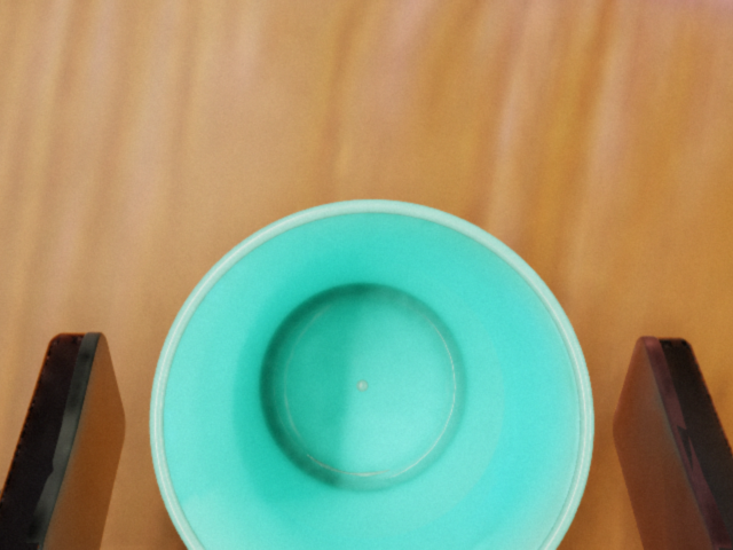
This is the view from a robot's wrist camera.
### How much distance separates the camera from point [163, 179], in inches? Roughly is fine. Number only.
7

### What is the distance between the camera and point [443, 157], in inches? Roughly is fine. Number only.
7

### Which is nearer to the camera, would you say: point [675, 376] or point [633, 41]?
point [675, 376]

### Need depth of point [255, 156] from the camera. I need it in inches. Roughly is fine. Number only.
7

### what is distance of point [731, 103] to the camera
I need it in inches. Roughly is fine. Number only.
7

